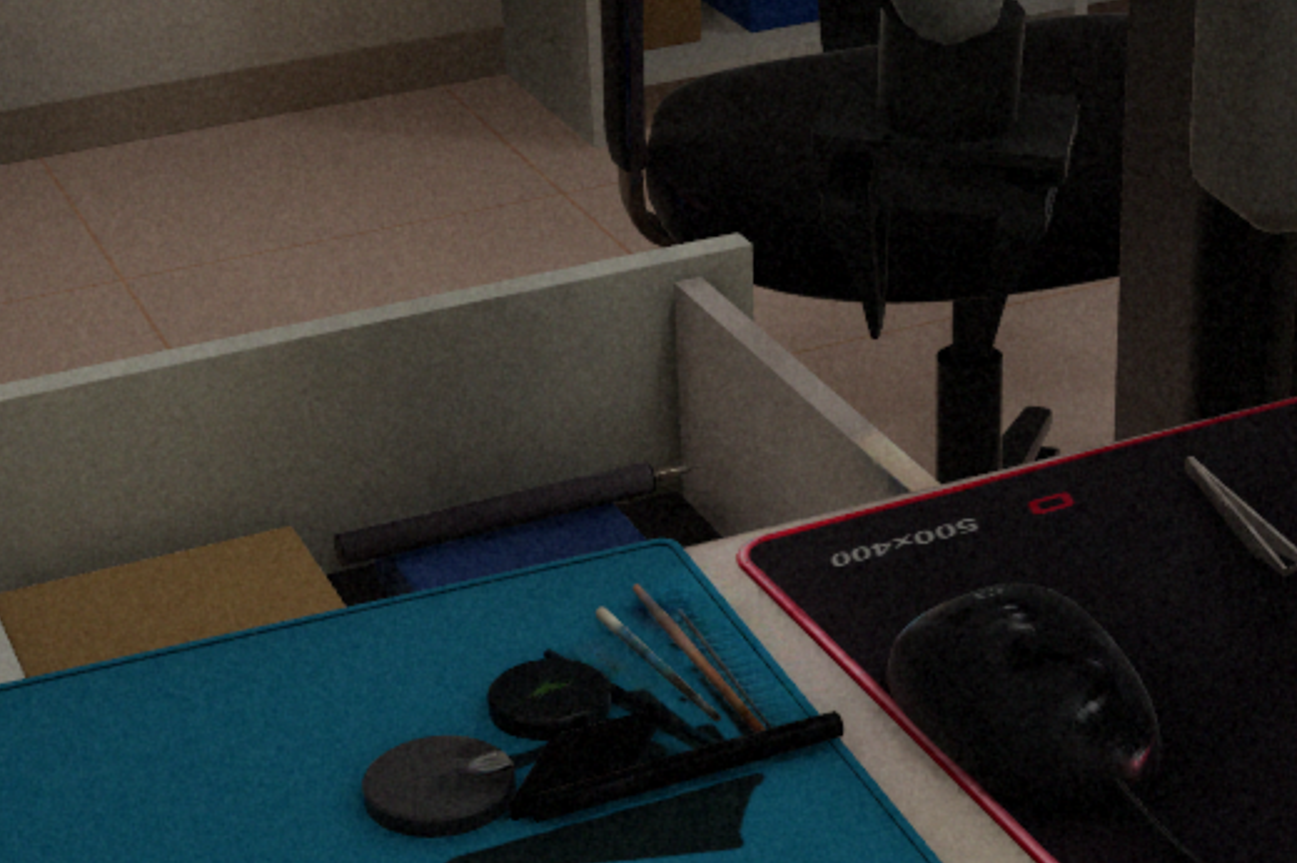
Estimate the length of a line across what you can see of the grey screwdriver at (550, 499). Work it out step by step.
Real size ≈ 18.2 cm
Opposite edges: (334, 551), (678, 470)
Size in the image = √((678 − 334)² + (551 − 470)²) = 353 px
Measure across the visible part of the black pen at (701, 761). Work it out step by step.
Real size ≈ 11.5 cm
Opposite edges: (531, 809), (842, 722)
Size in the image = √((842 − 531)² + (809 − 722)²) = 323 px
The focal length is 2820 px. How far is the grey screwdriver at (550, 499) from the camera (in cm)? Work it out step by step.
Depth = focal length × real size / size in the image = 2820 × 18.2 / 353 = 145.4 cm
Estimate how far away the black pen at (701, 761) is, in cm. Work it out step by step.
Depth = focal length × real size / size in the image = 2820 × 11.5 / 323 = 100.4 cm
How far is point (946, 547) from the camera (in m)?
1.103
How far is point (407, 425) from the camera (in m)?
1.426
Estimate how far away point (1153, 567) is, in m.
1.083
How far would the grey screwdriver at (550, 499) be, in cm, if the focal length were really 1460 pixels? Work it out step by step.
Depth = focal length × real size / size in the image = 1460 × 18.2 / 353 = 75.3 cm
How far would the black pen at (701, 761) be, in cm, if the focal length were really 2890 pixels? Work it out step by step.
Depth = focal length × real size / size in the image = 2890 × 11.5 / 323 = 102.9 cm
